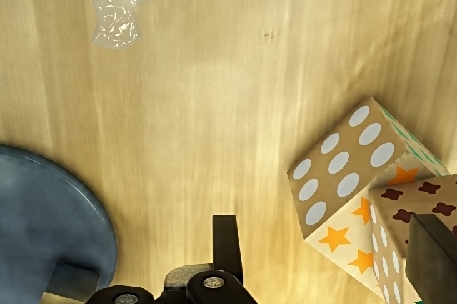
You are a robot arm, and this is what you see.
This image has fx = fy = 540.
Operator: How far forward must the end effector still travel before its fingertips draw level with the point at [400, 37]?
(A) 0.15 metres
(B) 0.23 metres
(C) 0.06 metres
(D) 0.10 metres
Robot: (A) 0.15 metres
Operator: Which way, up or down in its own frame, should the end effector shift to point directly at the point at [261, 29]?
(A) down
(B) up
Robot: (B) up
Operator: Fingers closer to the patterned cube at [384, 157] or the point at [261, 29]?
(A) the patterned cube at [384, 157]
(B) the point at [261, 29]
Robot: (A) the patterned cube at [384, 157]
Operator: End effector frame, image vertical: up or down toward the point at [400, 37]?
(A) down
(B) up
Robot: (B) up
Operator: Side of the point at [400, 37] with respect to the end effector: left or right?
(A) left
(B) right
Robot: (B) right
